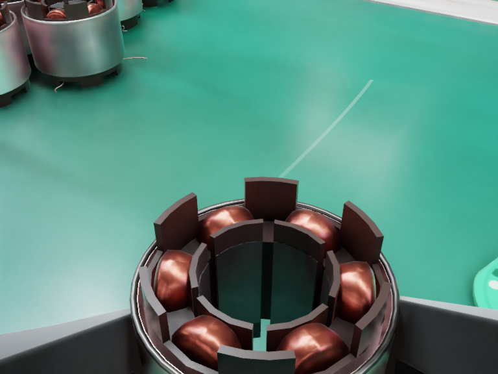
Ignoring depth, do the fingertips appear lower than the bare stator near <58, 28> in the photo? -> Yes.
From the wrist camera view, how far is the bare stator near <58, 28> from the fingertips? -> ~19.1 centimetres.
